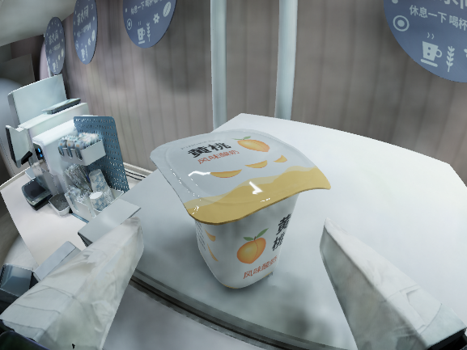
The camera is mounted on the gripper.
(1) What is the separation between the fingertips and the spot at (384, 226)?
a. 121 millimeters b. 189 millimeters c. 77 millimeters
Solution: a. 121 millimeters
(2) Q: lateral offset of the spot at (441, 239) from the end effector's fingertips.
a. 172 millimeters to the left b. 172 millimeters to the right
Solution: b. 172 millimeters to the right
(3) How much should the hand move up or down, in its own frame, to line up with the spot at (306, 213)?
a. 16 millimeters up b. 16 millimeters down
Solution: b. 16 millimeters down
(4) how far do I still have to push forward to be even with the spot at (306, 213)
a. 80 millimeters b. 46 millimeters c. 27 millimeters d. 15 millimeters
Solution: b. 46 millimeters
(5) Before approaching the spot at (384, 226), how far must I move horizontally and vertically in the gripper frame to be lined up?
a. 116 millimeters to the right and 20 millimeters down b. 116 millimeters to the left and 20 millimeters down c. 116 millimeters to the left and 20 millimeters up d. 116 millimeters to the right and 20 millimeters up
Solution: a. 116 millimeters to the right and 20 millimeters down
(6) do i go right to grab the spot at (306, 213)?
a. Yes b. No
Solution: a. Yes
